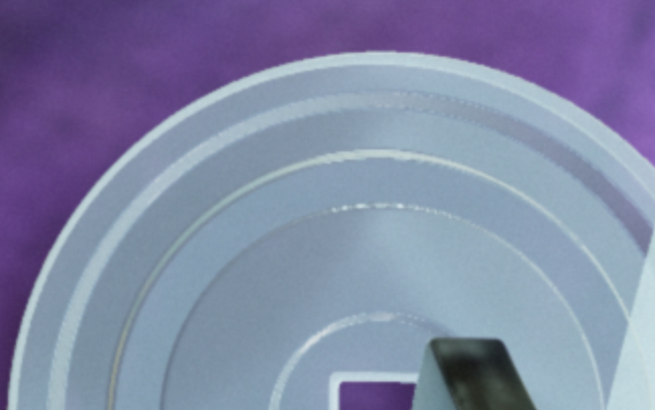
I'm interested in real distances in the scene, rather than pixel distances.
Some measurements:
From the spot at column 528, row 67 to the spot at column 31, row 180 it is 7.0 cm.
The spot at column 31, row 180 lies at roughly 11.2 cm from the camera.
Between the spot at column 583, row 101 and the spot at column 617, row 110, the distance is 0.5 cm.
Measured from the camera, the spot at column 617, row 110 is 12.7 cm away.
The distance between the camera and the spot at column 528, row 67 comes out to 12.5 cm.
